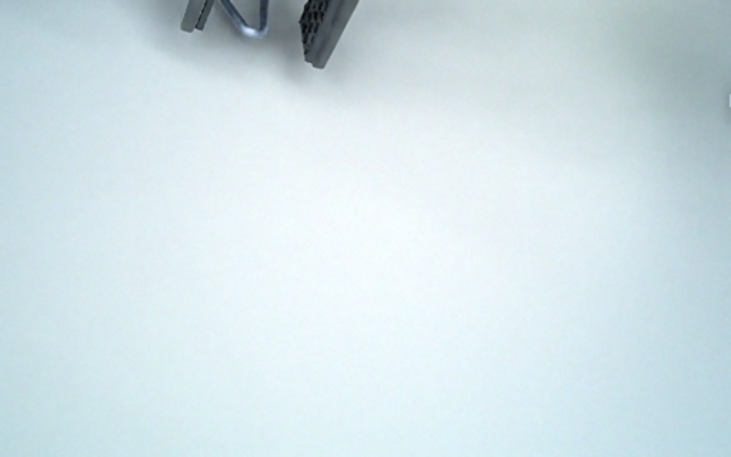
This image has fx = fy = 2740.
Determine whether the metal hook at (250, 32) is located at a distance greater than 200cm from the camera. (Y/N)
N

Give the depth of point (290, 80) relative to the camera. In centimetres, please. No need to be exact.
84cm

Which one's nearer, point (59, 430) or point (708, 132)?
point (59, 430)

In the actual world, the metal hook at (250, 32) is how far from point (290, 80)? In centimetres, please. No need to be exact.
2cm

how far away is point (403, 137) from the camera in this shot
In centimetres, please. No need to be exact.
84cm

dist point (89, 196) to point (403, 137)? In centimetres, please. No need to be exact.
11cm

